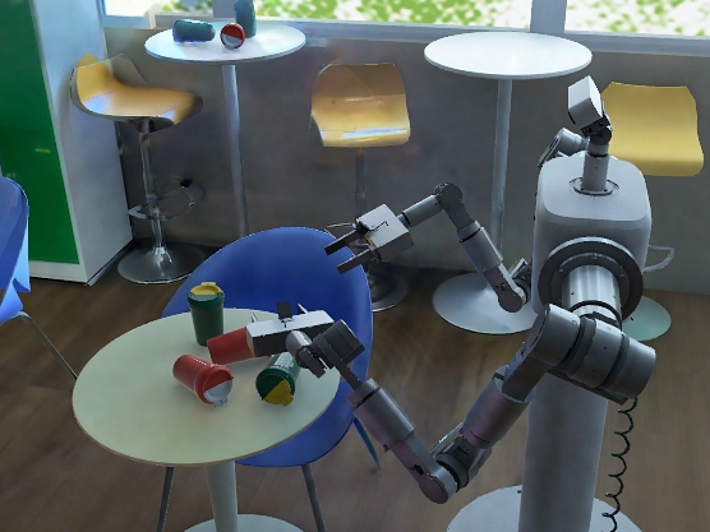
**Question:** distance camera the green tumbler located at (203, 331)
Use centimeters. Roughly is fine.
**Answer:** 212

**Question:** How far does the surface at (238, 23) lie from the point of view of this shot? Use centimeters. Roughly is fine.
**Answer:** 331

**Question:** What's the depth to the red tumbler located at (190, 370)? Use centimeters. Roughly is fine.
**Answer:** 194

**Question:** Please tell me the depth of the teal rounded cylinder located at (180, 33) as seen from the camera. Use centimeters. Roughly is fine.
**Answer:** 326

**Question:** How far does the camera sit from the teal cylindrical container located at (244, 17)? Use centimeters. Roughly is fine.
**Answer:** 328

